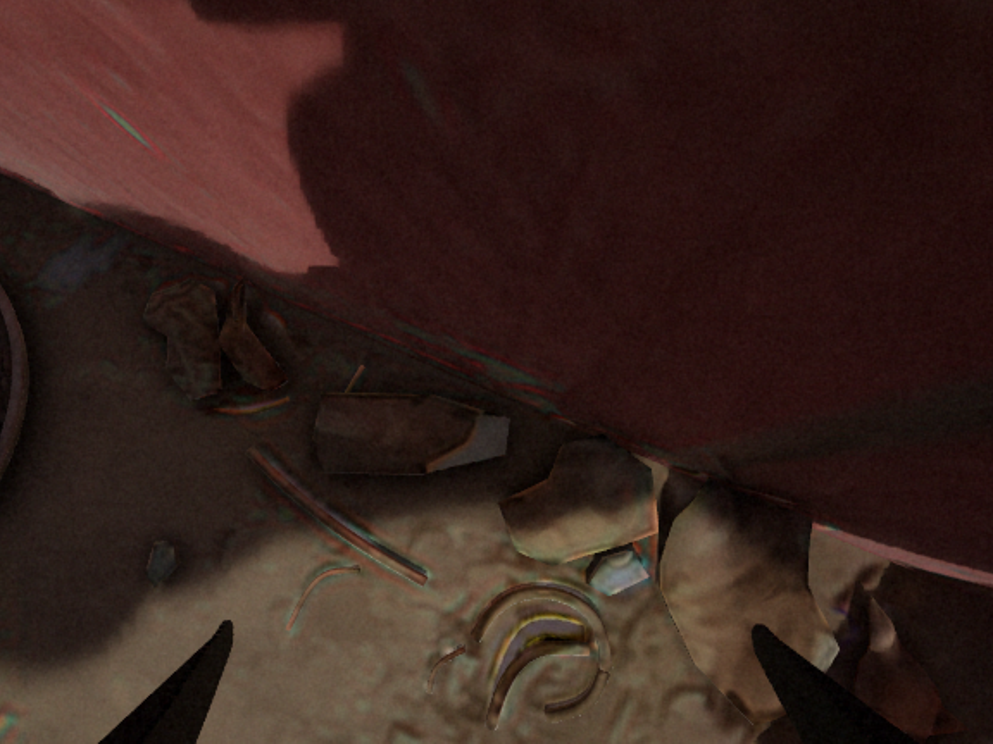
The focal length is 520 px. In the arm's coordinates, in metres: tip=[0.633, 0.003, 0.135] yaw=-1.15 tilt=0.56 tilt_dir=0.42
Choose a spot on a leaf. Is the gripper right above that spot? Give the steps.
Leaf: pixel (874, 681)
Going straight down, the gripper lands at: (469, 548)
Offset right in the image ≈ 0.132 m
Offset up in the image ≈ -0.040 m
Image right, in the arm's axes = (cos(yaw), sin(yaw)) = (cos(-1.15), sin(-1.15)) = (0.408, -0.913)
Image up, in the arm's axes = (-sin(yaw), cos(yaw)) = (0.913, 0.408)
Move = offset right · image right + offset up · image up = 0.132 · (0.408, -0.913) + (-0.040) · (0.913, 0.408) = (0.017, -0.137) m
Target = tip + move = (0.633, 0.003) + (0.017, -0.137) = (0.650, -0.134) m
Length of the move = √(0.017² + (-0.137)²) = 0.138 m
Lined up (within 0.02 m)? 0.138 ≥ 0.02, so no
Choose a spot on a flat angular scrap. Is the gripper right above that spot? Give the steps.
Flat angular scrap: pixel (416, 436)
Going straight down, the gripper lands at: (469, 548)
Offset right in the image ≈ -0.020 m
Offset up in the image ≈ 0.039 m
Image right, in the arm's axes = (cos(yaw), sin(yaw)) = (cos(-1.15), sin(-1.15)) = (0.408, -0.913)
Image up, in the arm's axes = (-sin(yaw), cos(yaw)) = (0.913, 0.408)
Move = offset right · image right + offset up · image up = -0.020 · (0.408, -0.913) + 0.039 · (0.913, 0.408) = (0.027, 0.034) m
Target = tip + move = (0.633, 0.003) + (0.027, 0.034) = (0.660, 0.037) m
Length of the move = √(0.027² + 0.034²) = 0.043 m
Lined up (within 0.02 m)? 0.043 ≥ 0.02, so no
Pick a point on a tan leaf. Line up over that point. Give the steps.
Tan leaf: pixel (573, 522)
Going straight down, the gripper lands at: (469, 548)
Offset right in the image ≈ 0.036 m
Offset up in the image ≈ 0.009 m
Image right, in the arm's axes = (cos(yaw), sin(yaw)) = (cos(-1.15), sin(-1.15)) = (0.408, -0.913)
Image up, in the arm's axes = (-sin(yaw), cos(yaw)) = (0.913, 0.408)
Move = offset right · image right + offset up · image up = 0.036 · (0.408, -0.913) + 0.009 · (0.913, 0.408) = (0.023, -0.029) m
Target = tip + move = (0.633, 0.003) + (0.023, -0.029) = (0.656, -0.026) m
Length of the move = √(0.023² + (-0.029)²) = 0.037 m
Already lined up (within 0.02 m)? 0.037 ≥ 0.02, so no
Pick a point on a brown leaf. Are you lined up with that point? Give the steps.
Brown leaf: pixel (192, 371)
Going straight down, the gripper lands at: (469, 548)
Offset right in the image ≈ -0.108 m
Offset up in the image ≈ 0.065 m
Image right, in the arm's axes = (cos(yaw), sin(yaw)) = (cos(-1.15), sin(-1.15)) = (0.408, -0.913)
Image up, in the arm's axes = (-sin(yaw), cos(yaw)) = (0.913, 0.408)
Move = offset right · image right + offset up · image up = -0.108 · (0.408, -0.913) + 0.065 · (0.913, 0.408) = (0.015, 0.125) m
Target = tip + move = (0.633, 0.003) + (0.015, 0.125) = (0.648, 0.128) m
Length of the move = √(0.015² + 0.125²) = 0.126 m
Lined up (within 0.02 m)? 0.126 ≥ 0.02, so no
